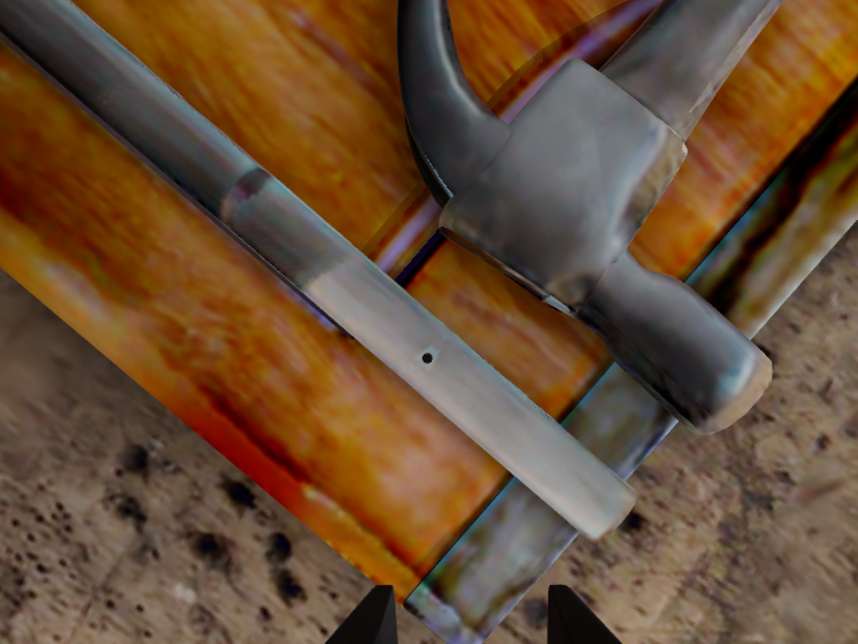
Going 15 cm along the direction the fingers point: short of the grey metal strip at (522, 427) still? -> Nope.
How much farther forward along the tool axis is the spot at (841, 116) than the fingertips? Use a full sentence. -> Ignoring sideways offset, the spot at (841, 116) is ahead of the fingertips along the approach axis by 10.5 cm.
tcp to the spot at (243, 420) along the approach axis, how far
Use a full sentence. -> The remaining forward travel before the fingers are even with the spot at (243, 420) is 7.8 cm.
